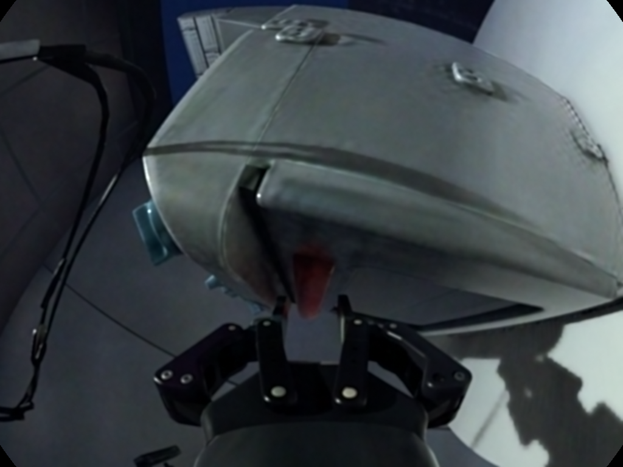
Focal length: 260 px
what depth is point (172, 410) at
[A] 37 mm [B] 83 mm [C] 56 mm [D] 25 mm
B
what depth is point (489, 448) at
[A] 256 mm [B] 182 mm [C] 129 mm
B
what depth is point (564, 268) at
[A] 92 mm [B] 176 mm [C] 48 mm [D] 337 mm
A
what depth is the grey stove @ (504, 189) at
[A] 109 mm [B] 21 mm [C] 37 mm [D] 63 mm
A
